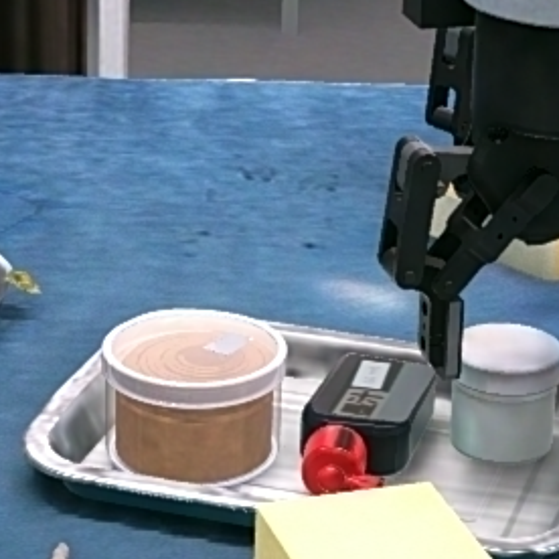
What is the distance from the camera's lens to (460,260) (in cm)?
95.1

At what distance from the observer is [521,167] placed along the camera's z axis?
943mm

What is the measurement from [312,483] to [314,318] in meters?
0.203

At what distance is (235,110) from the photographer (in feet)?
4.921

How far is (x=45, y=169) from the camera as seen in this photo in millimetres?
1390

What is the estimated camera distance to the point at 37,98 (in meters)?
1.511

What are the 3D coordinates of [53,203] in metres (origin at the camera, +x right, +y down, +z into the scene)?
(-0.130, -0.044, 1.338)

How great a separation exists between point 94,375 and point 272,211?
283 mm

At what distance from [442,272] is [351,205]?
397mm

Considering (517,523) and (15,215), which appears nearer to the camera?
(517,523)

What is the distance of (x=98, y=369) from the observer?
1083 mm

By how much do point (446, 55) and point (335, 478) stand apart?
0.991 ft

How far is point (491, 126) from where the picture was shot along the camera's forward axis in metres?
0.932

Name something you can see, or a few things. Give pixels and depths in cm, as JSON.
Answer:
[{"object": "white container", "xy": [511, 375], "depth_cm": 102.1}, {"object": "round container", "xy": [175, 406], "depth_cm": 99.6}, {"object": "black bottle", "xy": [343, 426], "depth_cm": 102.1}]

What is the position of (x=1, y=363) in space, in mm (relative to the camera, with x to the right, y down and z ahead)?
(-136, 41, 1138)

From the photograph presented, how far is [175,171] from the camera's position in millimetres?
1392
